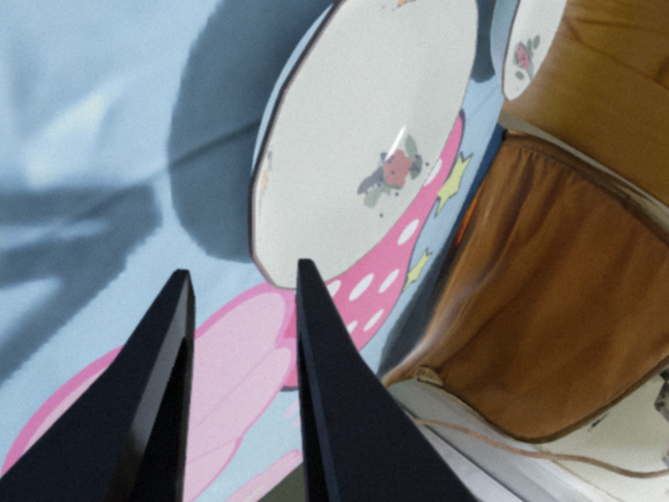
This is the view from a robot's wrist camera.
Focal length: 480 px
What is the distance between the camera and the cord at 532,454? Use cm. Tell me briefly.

Its depth is about 40.1 centimeters.

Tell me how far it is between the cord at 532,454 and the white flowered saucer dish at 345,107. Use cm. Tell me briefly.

The distance is about 39.9 centimeters.

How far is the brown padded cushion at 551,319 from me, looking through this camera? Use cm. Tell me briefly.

Its depth is about 48.3 centimeters.

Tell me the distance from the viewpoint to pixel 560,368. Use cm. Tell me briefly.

Approximately 49.4 centimeters.

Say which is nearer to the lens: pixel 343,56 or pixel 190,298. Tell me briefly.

Pixel 190,298.

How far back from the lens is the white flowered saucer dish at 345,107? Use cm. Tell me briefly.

Maybe 14.2 centimeters.

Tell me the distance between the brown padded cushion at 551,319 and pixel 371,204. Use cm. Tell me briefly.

That's roughly 38.5 centimeters.

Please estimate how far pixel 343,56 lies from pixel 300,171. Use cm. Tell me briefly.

~3.7 centimeters

